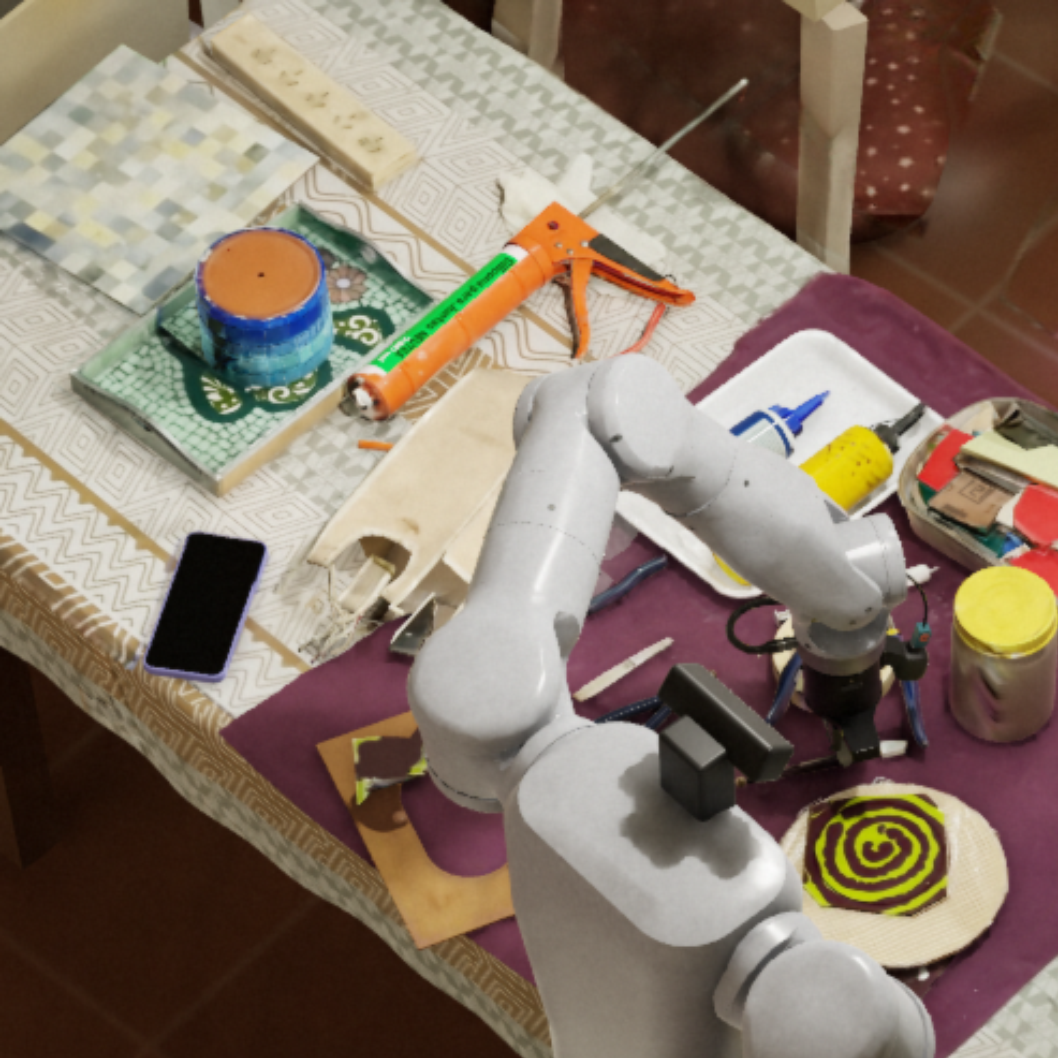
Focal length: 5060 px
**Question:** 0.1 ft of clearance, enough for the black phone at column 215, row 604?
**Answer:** no

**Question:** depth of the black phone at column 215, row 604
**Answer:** 14.8 ft

